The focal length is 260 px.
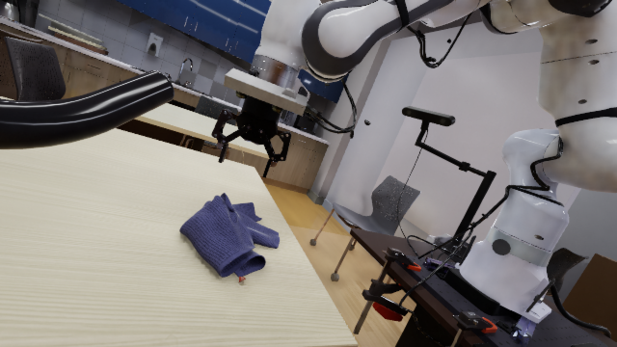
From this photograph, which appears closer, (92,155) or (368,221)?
(92,155)

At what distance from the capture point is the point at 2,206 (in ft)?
1.265

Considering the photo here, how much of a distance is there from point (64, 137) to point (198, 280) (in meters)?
0.381

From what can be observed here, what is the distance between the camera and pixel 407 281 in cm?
58.2

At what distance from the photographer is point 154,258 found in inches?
15.88

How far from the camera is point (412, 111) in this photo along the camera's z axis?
900mm

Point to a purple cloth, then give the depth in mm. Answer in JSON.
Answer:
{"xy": [213, 237], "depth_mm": 447}

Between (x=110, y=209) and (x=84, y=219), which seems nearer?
(x=84, y=219)

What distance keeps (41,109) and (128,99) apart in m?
0.022

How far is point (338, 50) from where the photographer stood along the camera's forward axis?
1.218 feet

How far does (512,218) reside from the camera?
559mm

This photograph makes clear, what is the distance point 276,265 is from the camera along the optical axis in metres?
0.512

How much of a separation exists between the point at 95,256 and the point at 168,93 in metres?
0.389

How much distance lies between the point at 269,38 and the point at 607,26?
573 millimetres

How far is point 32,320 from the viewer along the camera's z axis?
25.9 cm

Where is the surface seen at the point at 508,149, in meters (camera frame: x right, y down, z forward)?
(0.478, -0.056, 0.624)

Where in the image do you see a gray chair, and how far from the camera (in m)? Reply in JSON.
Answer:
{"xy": [33, 86], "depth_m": 1.282}

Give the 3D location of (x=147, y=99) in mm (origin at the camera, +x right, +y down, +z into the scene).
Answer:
(-56, -26, 91)

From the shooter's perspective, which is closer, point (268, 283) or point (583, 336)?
point (268, 283)
